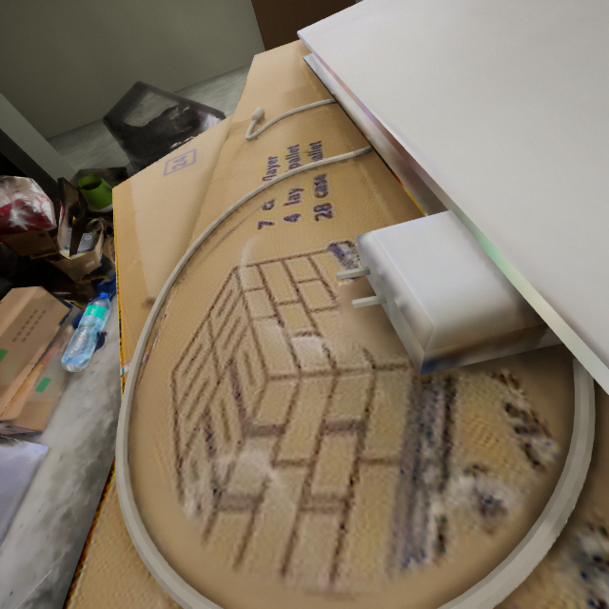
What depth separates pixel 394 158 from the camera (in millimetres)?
133

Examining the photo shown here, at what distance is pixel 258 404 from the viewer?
9.3 cm

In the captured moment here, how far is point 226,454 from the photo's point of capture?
0.09 meters

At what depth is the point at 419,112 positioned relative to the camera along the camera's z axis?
12.4cm

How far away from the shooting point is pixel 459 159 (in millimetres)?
95

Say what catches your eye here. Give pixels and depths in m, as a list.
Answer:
- white phone charger [462,317]: 0.066 m
- pale grey cable [528,557]: 0.055 m

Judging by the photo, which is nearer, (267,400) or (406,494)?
(406,494)

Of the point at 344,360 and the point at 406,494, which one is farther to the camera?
the point at 344,360

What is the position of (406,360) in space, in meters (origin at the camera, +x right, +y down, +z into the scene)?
(0.033, 0.018, 0.088)

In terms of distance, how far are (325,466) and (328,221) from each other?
0.355 ft

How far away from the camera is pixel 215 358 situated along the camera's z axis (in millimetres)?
108

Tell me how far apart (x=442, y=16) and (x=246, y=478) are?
302 mm

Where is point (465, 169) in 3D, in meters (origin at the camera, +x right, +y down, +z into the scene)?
(0.054, -0.045, 0.091)

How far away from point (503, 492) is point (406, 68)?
0.21 metres

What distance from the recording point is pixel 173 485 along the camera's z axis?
0.09m

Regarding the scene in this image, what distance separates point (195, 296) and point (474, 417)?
4.73 inches

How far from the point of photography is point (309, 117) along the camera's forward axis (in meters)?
0.22

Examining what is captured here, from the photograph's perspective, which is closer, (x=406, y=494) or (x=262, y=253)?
(x=406, y=494)
